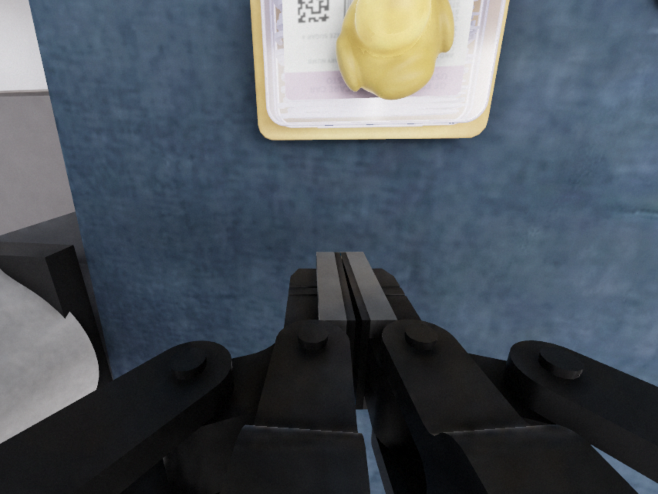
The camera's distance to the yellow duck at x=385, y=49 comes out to 98 millimetres.
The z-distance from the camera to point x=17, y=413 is 185 millimetres.
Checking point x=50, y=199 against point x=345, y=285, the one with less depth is point x=345, y=285.
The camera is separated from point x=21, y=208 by 1015 millimetres.
